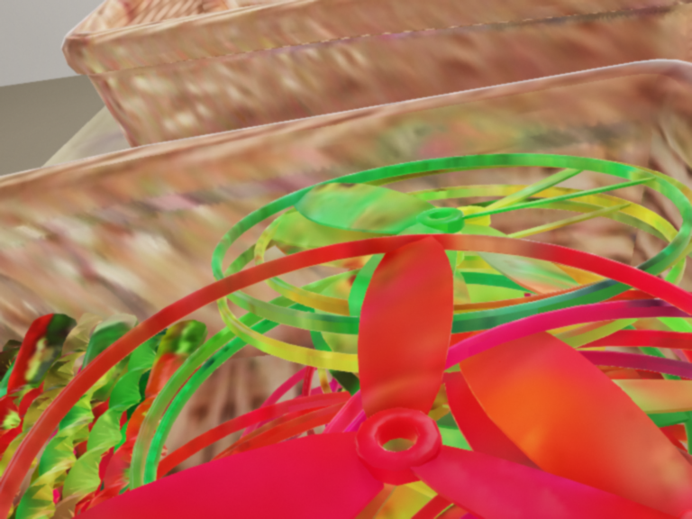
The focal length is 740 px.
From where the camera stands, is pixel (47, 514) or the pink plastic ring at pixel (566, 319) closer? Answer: the pink plastic ring at pixel (566, 319)
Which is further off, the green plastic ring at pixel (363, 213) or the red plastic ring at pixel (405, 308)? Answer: the green plastic ring
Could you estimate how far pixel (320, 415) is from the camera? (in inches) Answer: 6.6 in
